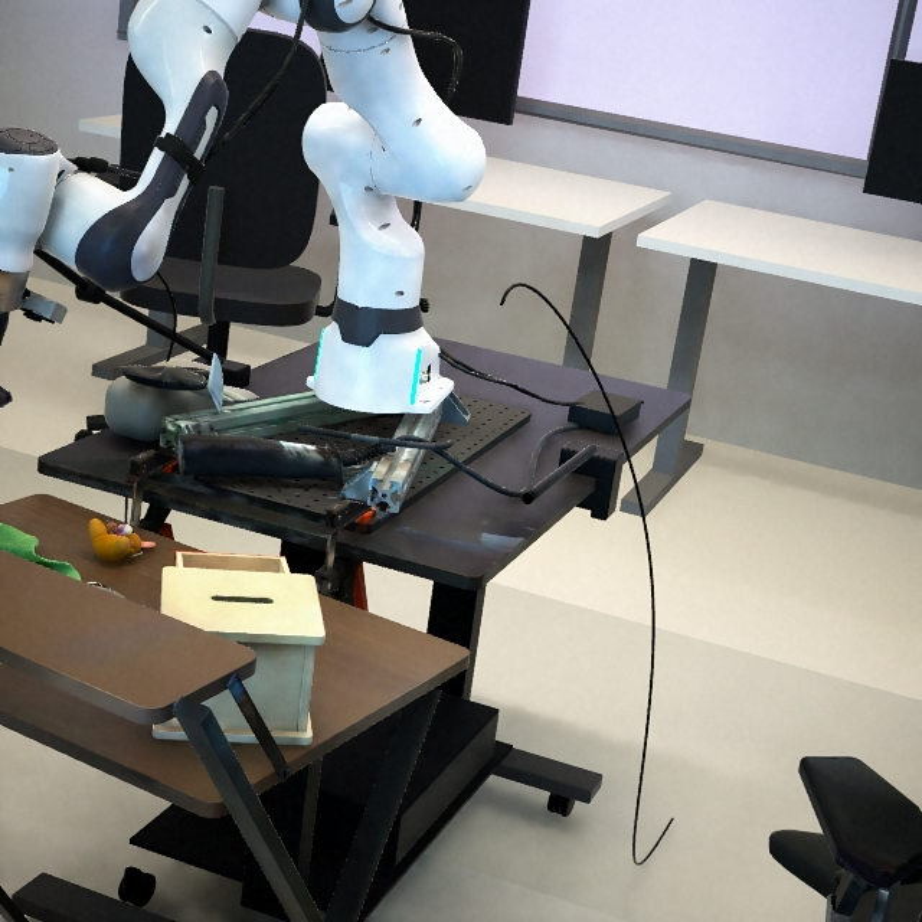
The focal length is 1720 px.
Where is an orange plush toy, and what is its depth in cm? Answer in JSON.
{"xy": [113, 551], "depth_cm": 193.0}
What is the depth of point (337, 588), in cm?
202.6
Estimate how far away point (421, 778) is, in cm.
261.7
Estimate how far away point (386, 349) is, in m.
2.254
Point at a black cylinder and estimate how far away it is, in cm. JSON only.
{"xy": [291, 460], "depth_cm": 211.5}
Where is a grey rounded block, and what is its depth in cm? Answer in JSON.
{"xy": [143, 408], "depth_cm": 222.1}
